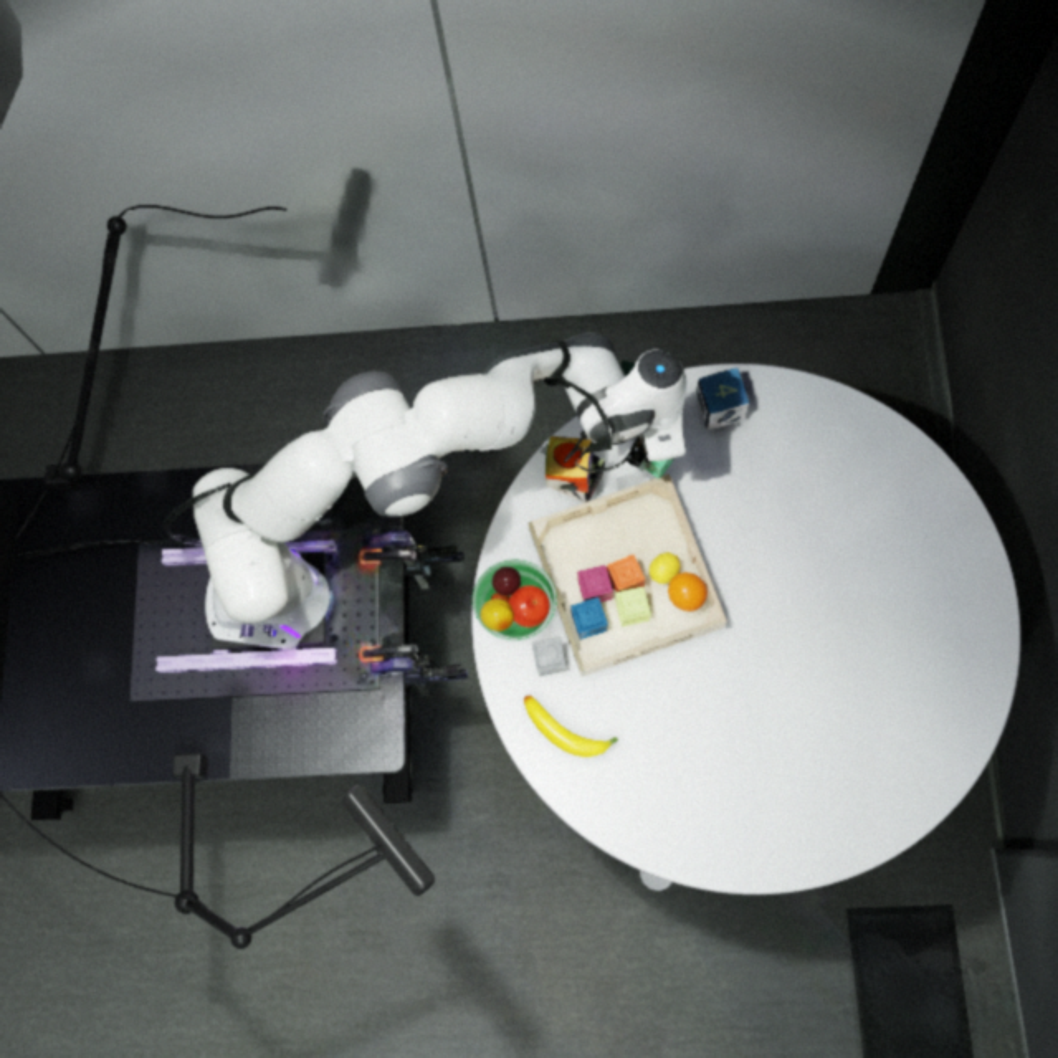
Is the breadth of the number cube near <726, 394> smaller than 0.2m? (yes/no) Yes
